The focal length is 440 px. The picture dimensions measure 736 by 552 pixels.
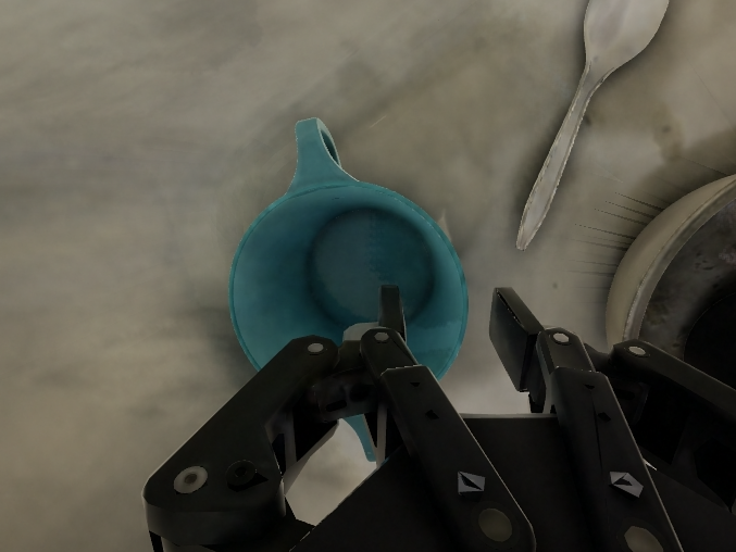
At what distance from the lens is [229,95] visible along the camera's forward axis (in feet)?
0.53

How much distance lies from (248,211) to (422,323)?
0.11 metres

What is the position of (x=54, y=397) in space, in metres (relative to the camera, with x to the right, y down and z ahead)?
(-0.091, 0.035, 0.132)

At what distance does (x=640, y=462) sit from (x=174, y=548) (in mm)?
82

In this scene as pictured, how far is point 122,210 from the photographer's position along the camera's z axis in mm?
163

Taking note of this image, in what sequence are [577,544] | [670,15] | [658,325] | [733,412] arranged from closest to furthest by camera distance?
1. [577,544]
2. [733,412]
3. [670,15]
4. [658,325]

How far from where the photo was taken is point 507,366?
0.494 feet

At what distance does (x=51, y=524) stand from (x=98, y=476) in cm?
1.6

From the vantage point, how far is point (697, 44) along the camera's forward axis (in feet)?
0.62

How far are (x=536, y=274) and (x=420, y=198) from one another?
0.07 meters

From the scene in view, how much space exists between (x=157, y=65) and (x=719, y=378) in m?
0.24

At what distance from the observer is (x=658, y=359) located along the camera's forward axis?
0.12 m

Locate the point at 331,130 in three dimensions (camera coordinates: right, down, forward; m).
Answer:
(-0.019, -0.074, 0.222)

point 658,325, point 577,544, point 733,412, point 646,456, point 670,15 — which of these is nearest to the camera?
point 577,544

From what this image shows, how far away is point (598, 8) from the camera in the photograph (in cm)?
18.6

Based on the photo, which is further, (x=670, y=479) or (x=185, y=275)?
(x=185, y=275)

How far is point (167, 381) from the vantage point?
0.17m

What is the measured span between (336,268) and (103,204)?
0.373 ft

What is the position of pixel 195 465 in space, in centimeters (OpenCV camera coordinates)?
(-3.1, 3.4, 8.1)

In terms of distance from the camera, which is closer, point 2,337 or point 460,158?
point 2,337

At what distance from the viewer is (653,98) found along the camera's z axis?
0.651ft

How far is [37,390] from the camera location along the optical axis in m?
0.13
